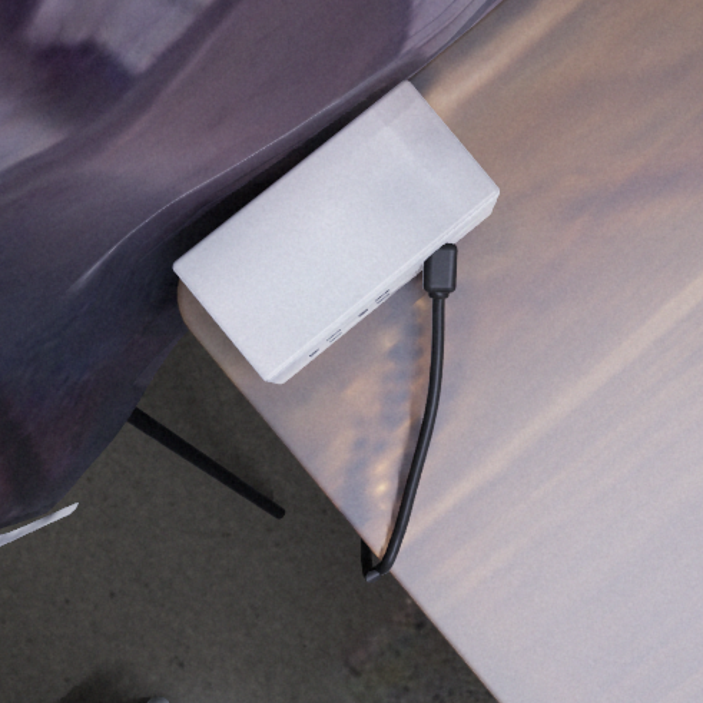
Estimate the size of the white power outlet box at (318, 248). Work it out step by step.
True size ≈ 13.9 cm
Edge pixels: (222, 328), (455, 137)
Size in pixels = √((455 - 222)² + (328 - 137)²) = 301 px
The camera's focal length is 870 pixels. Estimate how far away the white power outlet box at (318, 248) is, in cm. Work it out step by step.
Distance from the camera = focal length × true size / size in pixels = 870 × 13.9 / 301 = 40.2 cm
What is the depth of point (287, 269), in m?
0.399
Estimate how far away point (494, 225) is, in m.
0.454
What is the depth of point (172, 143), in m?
0.296
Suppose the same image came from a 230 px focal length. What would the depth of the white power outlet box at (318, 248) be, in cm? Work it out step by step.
Distance from the camera = focal length × true size / size in pixels = 230 × 13.9 / 301 = 10.6 cm
